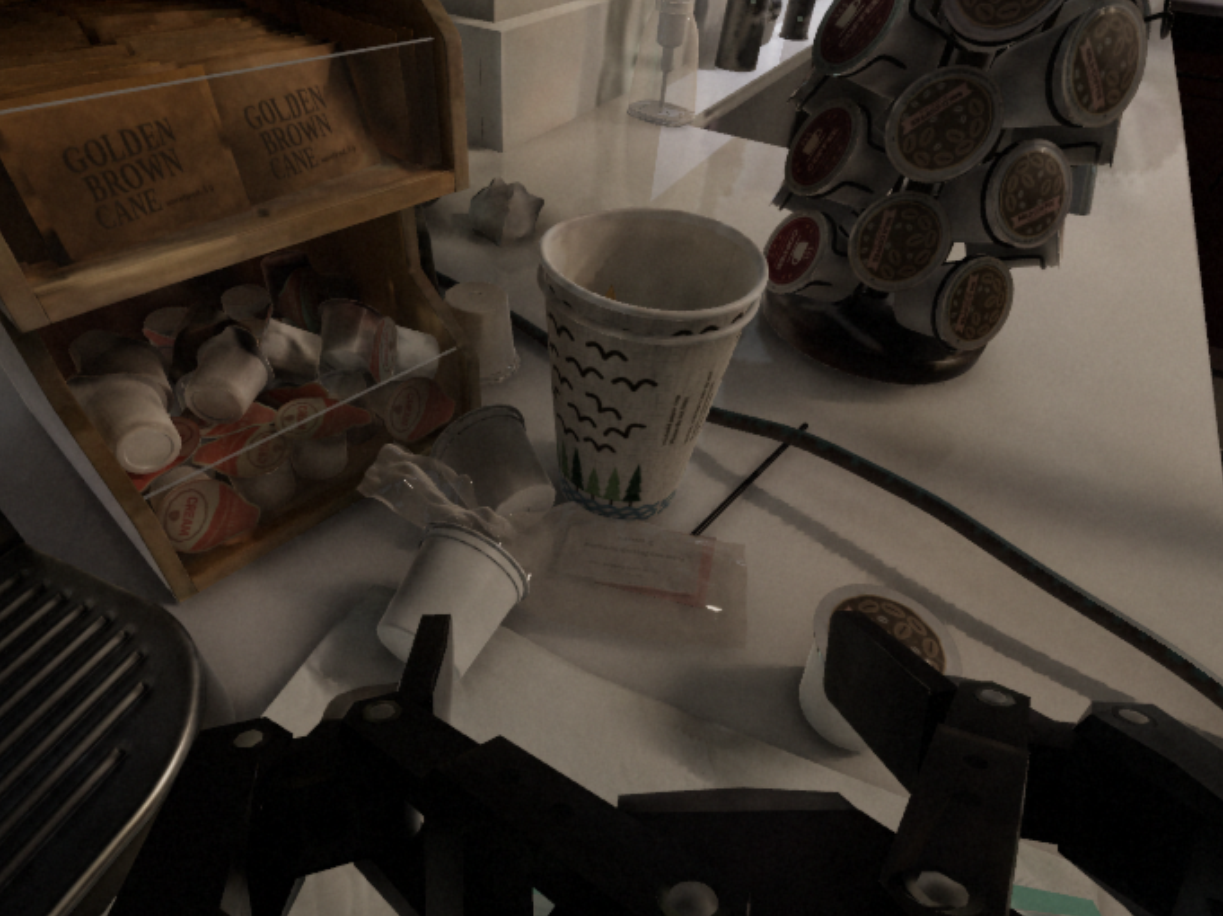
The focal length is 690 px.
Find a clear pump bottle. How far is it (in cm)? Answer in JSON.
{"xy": [667, 49], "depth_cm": 70.5}
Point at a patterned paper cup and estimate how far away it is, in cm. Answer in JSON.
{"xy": [620, 379], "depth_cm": 26.3}
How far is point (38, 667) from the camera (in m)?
0.220
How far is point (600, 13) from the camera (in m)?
0.724
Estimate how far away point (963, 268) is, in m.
0.374
